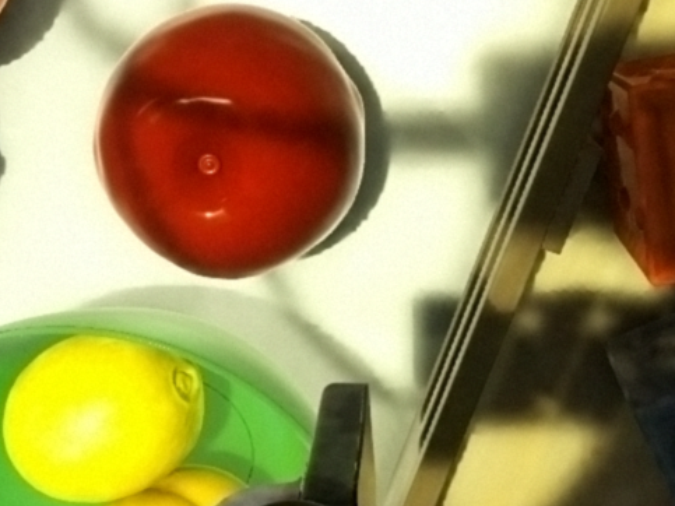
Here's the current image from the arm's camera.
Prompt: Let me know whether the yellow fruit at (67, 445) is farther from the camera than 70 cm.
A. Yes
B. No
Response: B.

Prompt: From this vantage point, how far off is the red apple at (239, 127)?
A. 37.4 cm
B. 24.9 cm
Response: B.

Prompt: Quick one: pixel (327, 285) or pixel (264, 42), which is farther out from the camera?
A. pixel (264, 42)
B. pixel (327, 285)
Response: B.

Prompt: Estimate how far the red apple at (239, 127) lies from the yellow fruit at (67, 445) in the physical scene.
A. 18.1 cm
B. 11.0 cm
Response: B.

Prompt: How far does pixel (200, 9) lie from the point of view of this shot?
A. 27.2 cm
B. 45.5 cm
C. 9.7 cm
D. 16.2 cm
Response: A.

